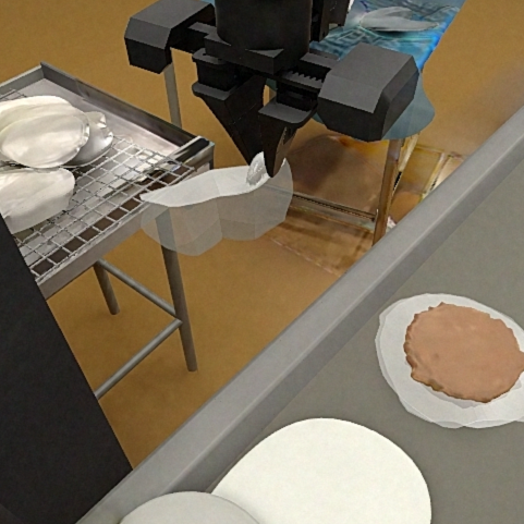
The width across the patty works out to 9.0 cm.
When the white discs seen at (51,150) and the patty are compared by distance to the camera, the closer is the patty.
